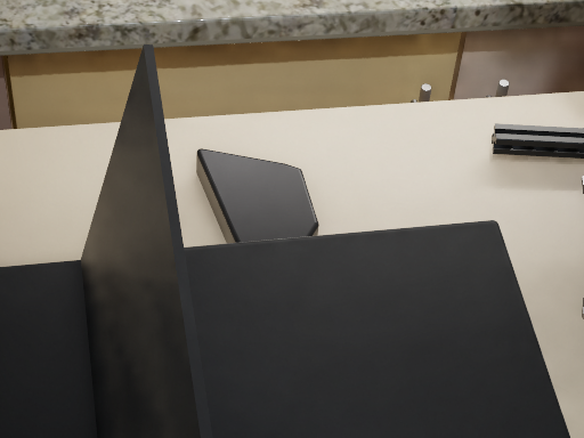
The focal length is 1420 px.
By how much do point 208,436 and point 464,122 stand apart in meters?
0.597

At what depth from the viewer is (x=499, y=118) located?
4.308 ft

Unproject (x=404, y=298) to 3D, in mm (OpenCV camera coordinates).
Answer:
(84, 59, 1063)

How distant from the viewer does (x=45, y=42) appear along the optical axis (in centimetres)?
130.7

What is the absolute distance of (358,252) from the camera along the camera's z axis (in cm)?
108.8

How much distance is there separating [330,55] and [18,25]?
31.0cm

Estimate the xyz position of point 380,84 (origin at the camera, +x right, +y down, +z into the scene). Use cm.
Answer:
(9.0, -13.7, 144.9)

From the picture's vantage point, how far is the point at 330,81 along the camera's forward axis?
1436 millimetres

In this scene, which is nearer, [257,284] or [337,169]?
[257,284]

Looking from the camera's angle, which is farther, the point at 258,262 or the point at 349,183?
the point at 349,183

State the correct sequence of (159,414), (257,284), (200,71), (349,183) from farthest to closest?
(200,71) → (349,183) → (257,284) → (159,414)

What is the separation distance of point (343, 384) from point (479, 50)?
533 millimetres

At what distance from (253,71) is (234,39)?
0.263ft

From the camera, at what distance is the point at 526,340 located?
104.5 centimetres

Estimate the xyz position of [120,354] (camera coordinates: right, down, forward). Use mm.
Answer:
(-120, 94, 990)

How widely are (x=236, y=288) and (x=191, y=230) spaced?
0.156 metres

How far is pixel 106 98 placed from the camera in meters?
1.412

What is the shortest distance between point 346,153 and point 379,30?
149 mm

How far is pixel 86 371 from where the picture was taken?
1.082 metres

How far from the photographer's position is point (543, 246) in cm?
121.6

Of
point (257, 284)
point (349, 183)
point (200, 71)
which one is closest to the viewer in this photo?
point (257, 284)

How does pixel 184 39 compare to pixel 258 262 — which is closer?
pixel 258 262

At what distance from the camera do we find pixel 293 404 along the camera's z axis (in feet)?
3.266
